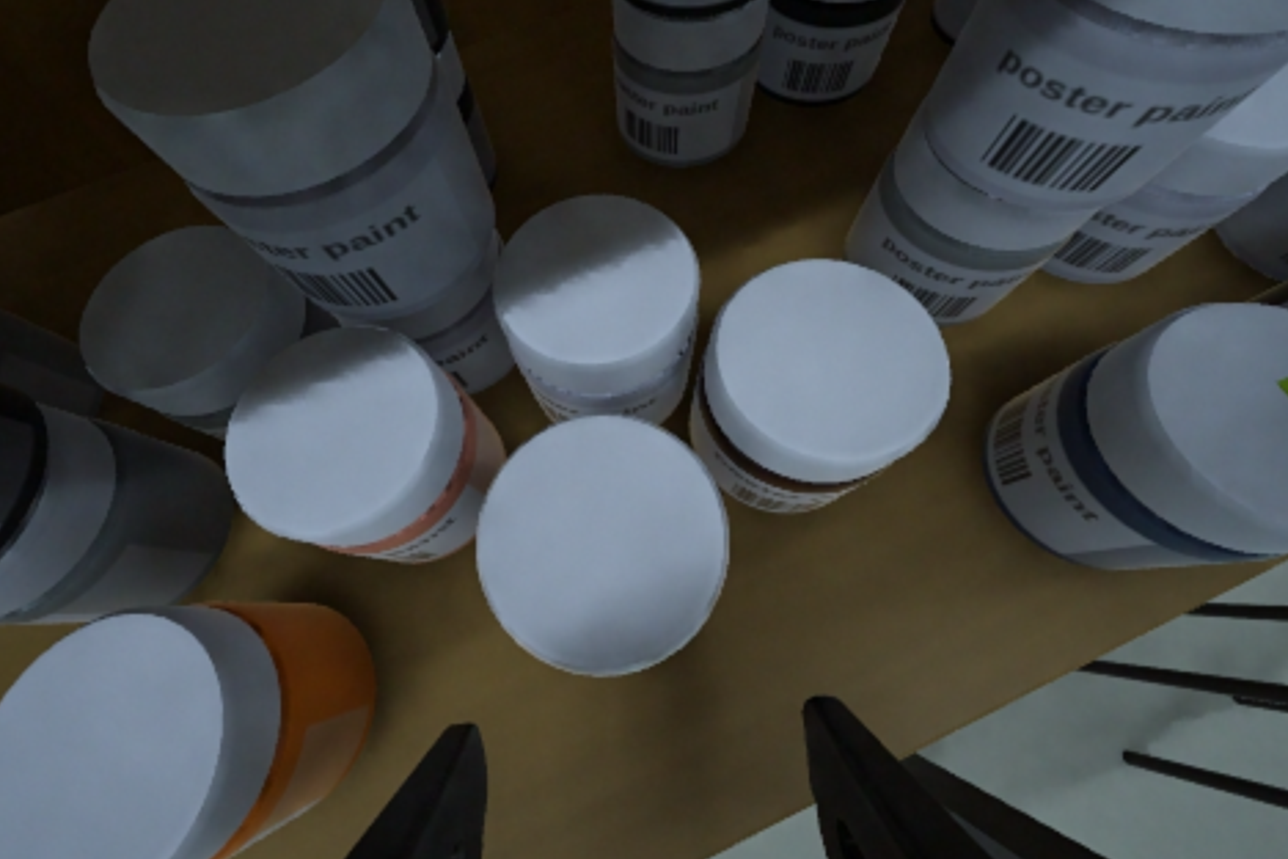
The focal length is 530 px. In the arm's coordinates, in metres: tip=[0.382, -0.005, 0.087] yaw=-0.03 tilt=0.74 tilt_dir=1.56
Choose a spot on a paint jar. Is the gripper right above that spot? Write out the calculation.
Paint jar: at (939, 262)
Going straight down, the gripper lands at: (643, 692)
Error right in the picture ≈ 0.085 m
Error up in the picture ≈ 0.096 m
Picture right, in the arm's axes = (cos(yaw), sin(yaw)) = (cos(-0.03), sin(-0.03)) = (1.000, -0.030)
Picture up, in the arm's axes = (-sin(yaw), cos(yaw)) = (0.030, 1.000)
Move = error right × picture right + error up × picture up = 0.085 × (1.000, -0.030) + 0.096 × (0.030, 1.000) = (0.088, 0.093) m
New position = tip + move = (0.382, -0.005) + (0.088, 0.093) = (0.470, 0.088) m
Distance to move = √(0.088² + 0.093²) = 0.128 m
Lined up (within 0.02 m)? 0.128 ≥ 0.02, so no
